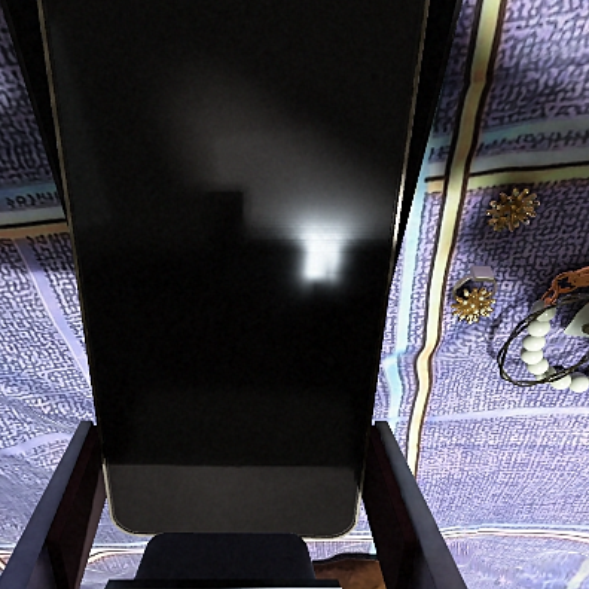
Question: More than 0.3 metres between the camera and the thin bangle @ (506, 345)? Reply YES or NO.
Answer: NO

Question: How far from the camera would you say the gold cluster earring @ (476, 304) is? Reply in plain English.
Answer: From where the picture was taken, the gold cluster earring @ (476, 304) is about 0.231 metres away.

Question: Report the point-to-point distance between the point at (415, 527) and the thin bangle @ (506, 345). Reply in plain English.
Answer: The direct distance between the point at (415, 527) and the thin bangle @ (506, 345) works out to 0.133 metres.

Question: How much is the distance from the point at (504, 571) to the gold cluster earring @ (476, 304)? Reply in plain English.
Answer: A straight line from the point at (504, 571) to the gold cluster earring @ (476, 304) would be 0.353 metres long.

